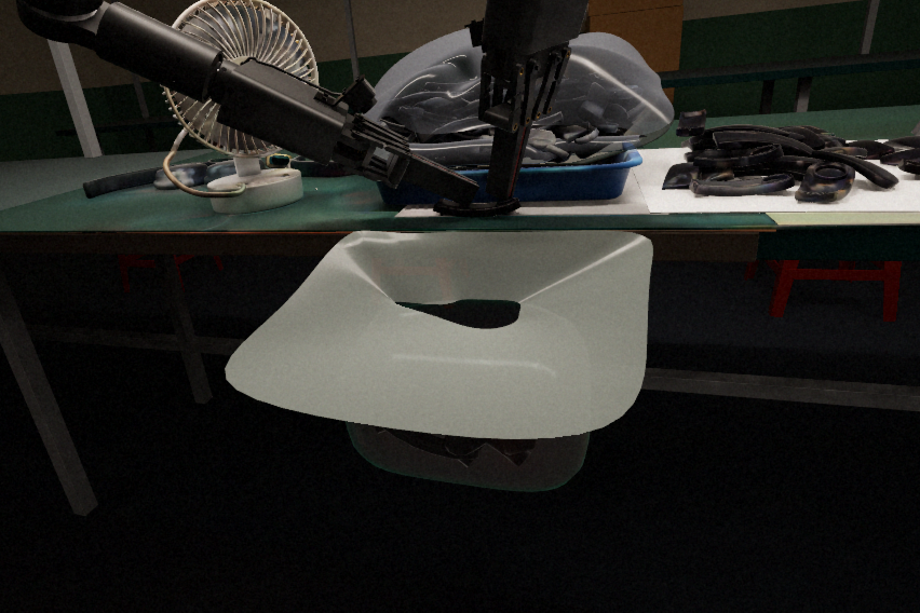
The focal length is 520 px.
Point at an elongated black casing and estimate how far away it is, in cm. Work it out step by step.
Location: (461, 210)
Edge pixels: (433, 208), (519, 207)
Size in the image = sqrt((519 - 433)**2 + (208 - 207)**2) = 86 px
Actual size ~ 8.1 cm
Depth = focal length * actual size / size in the image = 520 * 8.1 / 86 = 49.0 cm
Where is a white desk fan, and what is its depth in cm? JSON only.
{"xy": [266, 193], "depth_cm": 60.3}
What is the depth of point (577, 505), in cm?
108.4
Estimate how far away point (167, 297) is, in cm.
144.6
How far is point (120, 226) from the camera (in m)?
0.612
